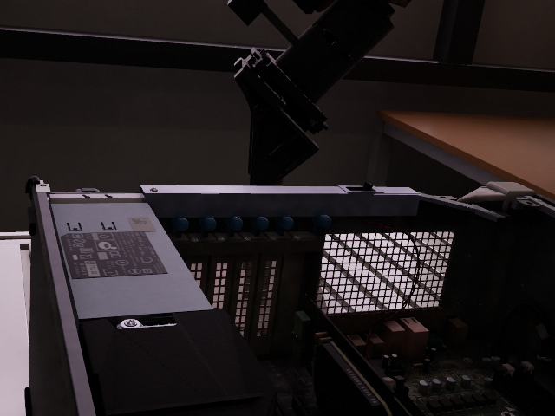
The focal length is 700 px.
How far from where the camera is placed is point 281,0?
2.07 metres

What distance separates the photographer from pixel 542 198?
1.959ft

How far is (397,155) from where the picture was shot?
7.921 feet

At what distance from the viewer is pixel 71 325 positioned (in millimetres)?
300

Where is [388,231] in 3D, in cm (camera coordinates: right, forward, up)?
(9.4, 58.7, -2.0)

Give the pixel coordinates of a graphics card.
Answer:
[336,382]

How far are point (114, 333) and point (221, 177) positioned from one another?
1.90 meters

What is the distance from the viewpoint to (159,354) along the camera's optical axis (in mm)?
301

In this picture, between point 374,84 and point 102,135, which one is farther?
point 374,84

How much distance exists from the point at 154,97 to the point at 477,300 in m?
1.55

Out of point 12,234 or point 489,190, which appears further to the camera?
point 12,234

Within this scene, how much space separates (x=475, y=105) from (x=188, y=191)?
212.9cm

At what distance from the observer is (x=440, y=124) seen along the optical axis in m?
2.13

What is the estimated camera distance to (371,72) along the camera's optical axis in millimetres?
2152

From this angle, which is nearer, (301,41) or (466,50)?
(301,41)

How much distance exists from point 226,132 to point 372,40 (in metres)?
1.53

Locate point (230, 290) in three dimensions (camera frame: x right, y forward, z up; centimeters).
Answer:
(-3.7, 55.1, -6.5)

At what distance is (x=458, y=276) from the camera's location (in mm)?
631
